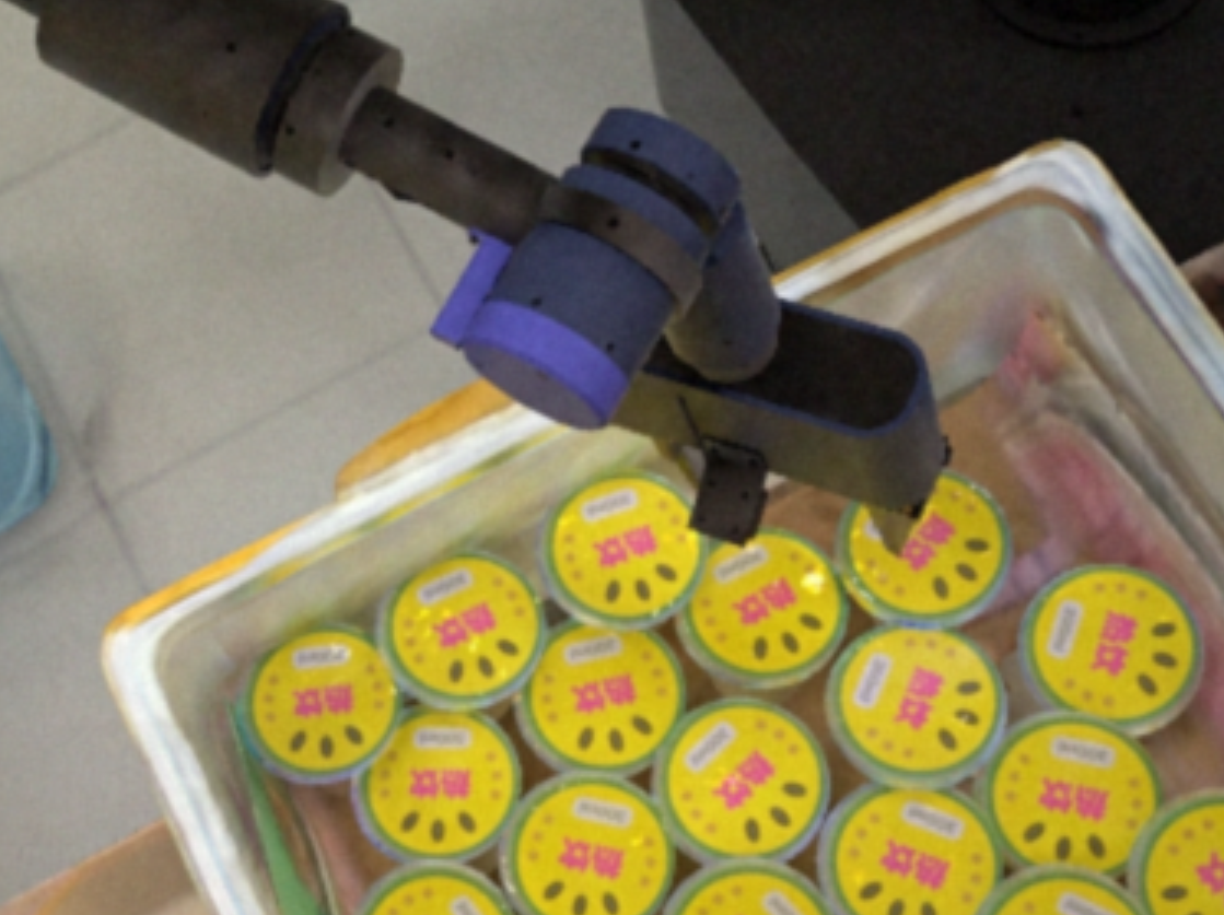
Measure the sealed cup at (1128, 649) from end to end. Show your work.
True size ≈ 9.2 cm
Edges: (1024, 618), (1200, 672)
Size in pixels = √((1200 − 1024)² + (672 − 618)²) = 184 px
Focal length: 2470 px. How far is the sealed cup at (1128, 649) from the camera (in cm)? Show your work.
Depth = focal length × true size / size in pixels = 2470 × 9.2 / 184 = 123.5 cm
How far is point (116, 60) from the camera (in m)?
0.898
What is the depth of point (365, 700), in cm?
136.0
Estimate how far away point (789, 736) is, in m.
1.315
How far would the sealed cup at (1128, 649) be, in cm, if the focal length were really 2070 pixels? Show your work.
Depth = focal length × true size / size in pixels = 2070 × 9.2 / 184 = 103.5 cm
